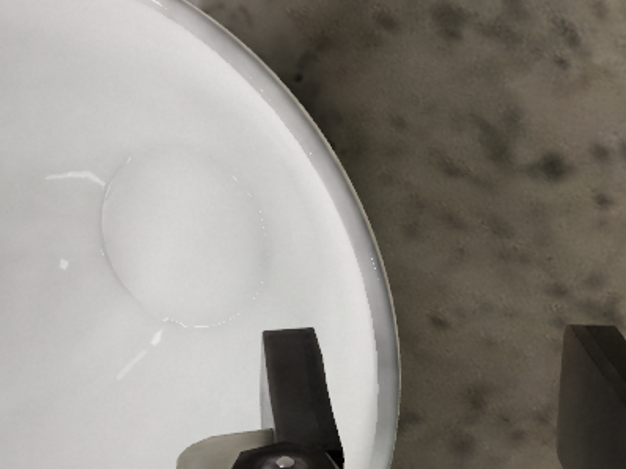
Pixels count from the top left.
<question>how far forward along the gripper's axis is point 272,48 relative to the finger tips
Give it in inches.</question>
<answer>3.0 in</answer>
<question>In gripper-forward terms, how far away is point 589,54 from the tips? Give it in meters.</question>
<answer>0.049 m</answer>
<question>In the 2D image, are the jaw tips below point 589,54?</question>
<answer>yes</answer>
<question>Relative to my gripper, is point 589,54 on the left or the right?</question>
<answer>right</answer>
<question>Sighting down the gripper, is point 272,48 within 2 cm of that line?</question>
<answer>no</answer>
